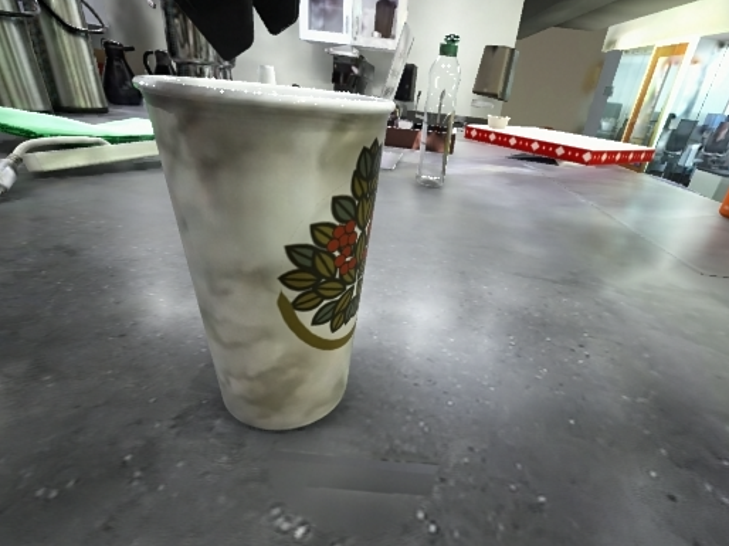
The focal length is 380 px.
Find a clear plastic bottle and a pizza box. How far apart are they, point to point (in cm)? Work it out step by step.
Clear plastic bottle: at (443, 95), depth ~ 62.0 cm
Pizza box: at (552, 143), depth ~ 118.6 cm
Offset in the image plane ~ 43.2 cm
Depth offset = 118.6 - 62.0 = 56.6 cm
Distance = sqrt(offset in the image plane**2 + depth offset**2) = sqrt(43.2**2 + 56.6**2) = 71.2 cm
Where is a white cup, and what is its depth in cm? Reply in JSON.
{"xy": [268, 231], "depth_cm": 12.8}
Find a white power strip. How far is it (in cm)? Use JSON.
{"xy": [2, 172], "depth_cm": 41.1}
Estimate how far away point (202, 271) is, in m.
0.143
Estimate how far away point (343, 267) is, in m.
0.152
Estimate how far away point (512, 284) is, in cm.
35.6
